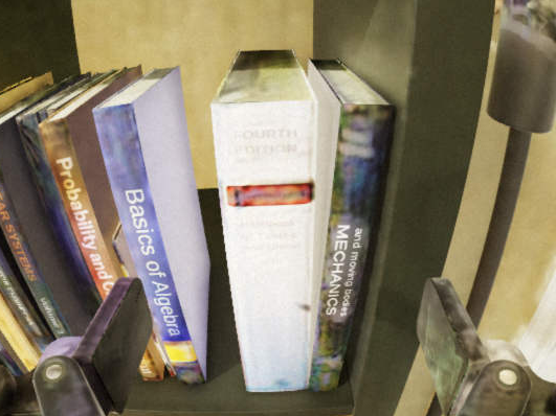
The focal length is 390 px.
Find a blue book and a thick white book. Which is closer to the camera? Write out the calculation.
Blue book: pixel (173, 224), depth ≈ 26.2 cm
Thick white book: pixel (258, 180), depth ≈ 20.2 cm
Compare the depths: 20.2 < 26.2
Closer: thick white book
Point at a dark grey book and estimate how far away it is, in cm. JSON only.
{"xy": [18, 212], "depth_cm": 21.3}
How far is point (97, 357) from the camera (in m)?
0.083
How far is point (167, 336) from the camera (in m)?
0.276
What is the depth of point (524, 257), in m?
0.633
